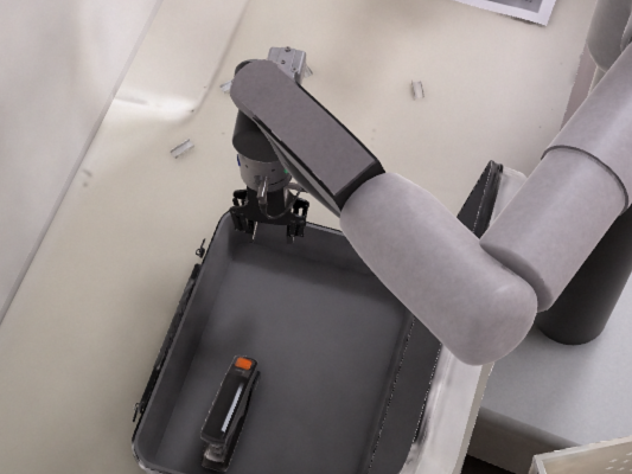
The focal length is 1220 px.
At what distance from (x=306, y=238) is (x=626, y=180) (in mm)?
558

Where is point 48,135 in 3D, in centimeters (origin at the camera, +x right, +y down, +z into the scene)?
(-33.2, -12.5, 150.9)

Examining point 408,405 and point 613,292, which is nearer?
point 408,405

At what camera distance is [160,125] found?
5.492ft

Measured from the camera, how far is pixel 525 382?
2017 mm

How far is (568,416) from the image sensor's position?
198.8 cm

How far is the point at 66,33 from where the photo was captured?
1.478m

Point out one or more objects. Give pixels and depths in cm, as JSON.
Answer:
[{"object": "black stapler", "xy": [225, 403], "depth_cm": 140.1}]

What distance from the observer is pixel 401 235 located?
3.450 feet

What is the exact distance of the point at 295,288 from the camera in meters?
1.549

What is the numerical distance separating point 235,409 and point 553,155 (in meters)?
0.514

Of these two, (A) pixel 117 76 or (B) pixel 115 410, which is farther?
(A) pixel 117 76

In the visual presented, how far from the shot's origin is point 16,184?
1458 millimetres

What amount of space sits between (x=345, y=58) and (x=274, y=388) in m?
0.506

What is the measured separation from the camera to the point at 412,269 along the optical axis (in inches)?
40.98

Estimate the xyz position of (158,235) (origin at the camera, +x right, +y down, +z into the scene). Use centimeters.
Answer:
(-20.6, -0.2, 159.2)

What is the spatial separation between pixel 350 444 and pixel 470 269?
0.493m

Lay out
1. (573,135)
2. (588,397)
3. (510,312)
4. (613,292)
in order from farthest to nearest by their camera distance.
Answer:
(588,397) > (613,292) > (573,135) > (510,312)
